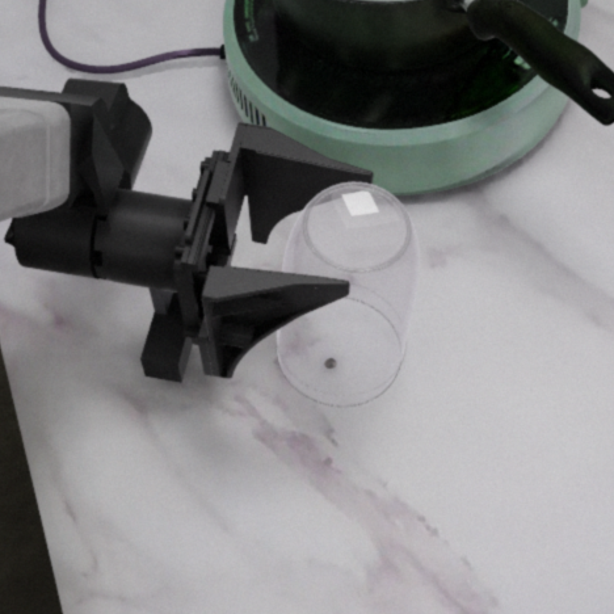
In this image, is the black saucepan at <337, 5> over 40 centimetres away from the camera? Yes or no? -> Yes
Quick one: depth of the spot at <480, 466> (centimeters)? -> 77.4 centimetres
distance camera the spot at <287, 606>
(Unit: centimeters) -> 73.4 centimetres
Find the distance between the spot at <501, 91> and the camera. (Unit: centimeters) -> 85.7 centimetres
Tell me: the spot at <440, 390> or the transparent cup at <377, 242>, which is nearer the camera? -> The transparent cup at <377, 242>
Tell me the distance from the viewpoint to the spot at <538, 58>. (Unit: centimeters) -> 74.9 centimetres
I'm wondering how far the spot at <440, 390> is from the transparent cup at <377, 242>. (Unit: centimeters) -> 16.5 centimetres
